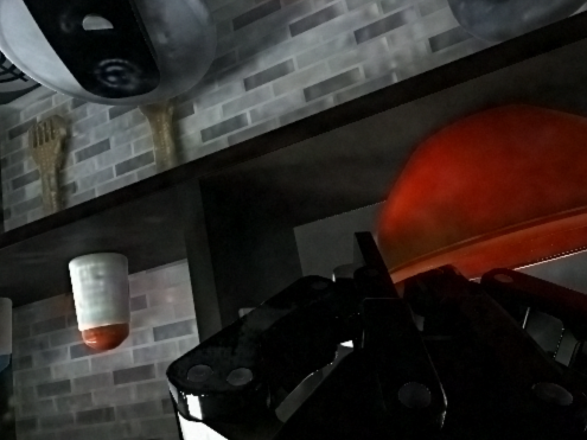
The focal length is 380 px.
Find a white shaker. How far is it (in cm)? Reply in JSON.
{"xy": [95, 297], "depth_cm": 23.4}
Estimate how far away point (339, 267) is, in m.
0.140
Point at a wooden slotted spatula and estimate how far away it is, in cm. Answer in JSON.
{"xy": [48, 152], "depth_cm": 36.7}
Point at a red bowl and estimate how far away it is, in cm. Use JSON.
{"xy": [476, 176], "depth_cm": 11.6}
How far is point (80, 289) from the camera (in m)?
0.235
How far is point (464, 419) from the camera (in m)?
0.070
